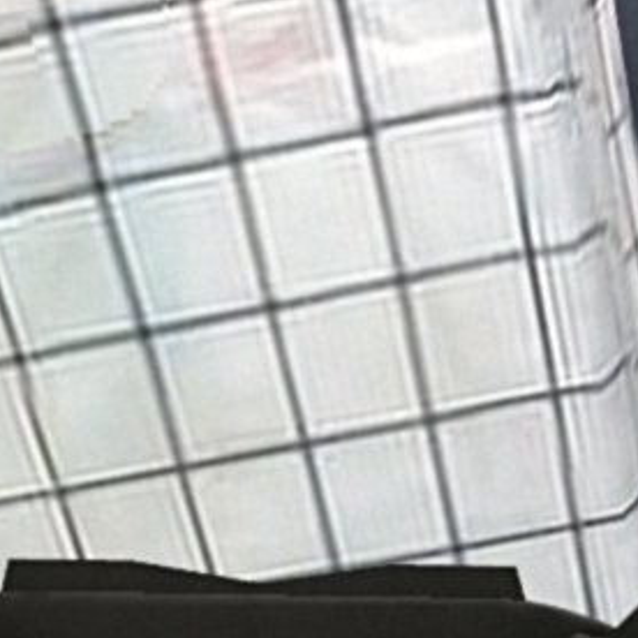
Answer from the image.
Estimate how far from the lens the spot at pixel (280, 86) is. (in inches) 16.3
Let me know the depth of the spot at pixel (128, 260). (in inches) 17.1
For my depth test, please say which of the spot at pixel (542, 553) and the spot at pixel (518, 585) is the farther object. spot at pixel (542, 553)
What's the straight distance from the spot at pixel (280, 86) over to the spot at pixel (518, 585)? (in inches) 13.0
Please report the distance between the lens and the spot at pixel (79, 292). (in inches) 17.2
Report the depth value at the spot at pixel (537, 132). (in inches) 16.7
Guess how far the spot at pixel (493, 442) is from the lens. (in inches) 18.5
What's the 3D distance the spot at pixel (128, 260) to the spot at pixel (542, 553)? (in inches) 6.4
